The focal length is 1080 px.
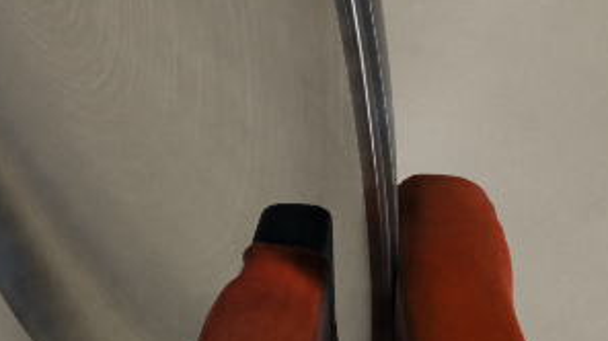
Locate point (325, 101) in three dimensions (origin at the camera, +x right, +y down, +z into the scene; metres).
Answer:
(0.002, -0.008, 0.124)

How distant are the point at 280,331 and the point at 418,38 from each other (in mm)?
232

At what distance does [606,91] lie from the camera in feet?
1.039

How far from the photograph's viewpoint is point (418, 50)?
312 mm

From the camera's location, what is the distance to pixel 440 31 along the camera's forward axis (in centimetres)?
31.1

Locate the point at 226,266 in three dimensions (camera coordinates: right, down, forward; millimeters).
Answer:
(-12, 15, 176)

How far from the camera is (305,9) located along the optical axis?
119mm

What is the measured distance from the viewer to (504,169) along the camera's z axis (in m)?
0.321

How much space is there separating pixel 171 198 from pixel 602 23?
0.175 metres

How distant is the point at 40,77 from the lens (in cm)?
22.1

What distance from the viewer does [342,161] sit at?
12.6 cm

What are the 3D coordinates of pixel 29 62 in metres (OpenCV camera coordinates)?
(-0.055, -0.022, 0.223)

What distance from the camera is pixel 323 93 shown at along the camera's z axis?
0.123 metres

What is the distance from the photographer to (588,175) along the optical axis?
32.2 centimetres
